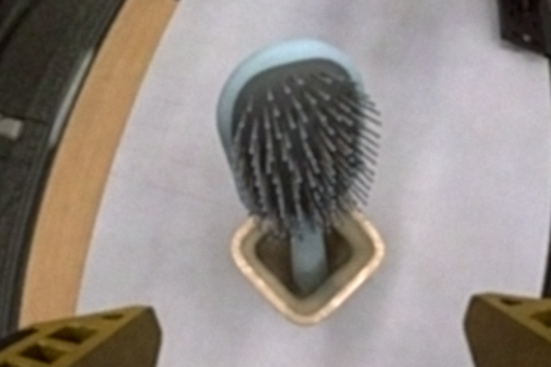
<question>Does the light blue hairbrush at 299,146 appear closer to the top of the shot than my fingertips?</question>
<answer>Yes.</answer>
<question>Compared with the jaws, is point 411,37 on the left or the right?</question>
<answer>Right.</answer>
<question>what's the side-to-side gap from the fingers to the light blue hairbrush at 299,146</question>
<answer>0.3 cm left.</answer>
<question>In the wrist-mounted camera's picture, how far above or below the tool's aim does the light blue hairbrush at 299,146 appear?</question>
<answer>2.7 cm up.</answer>
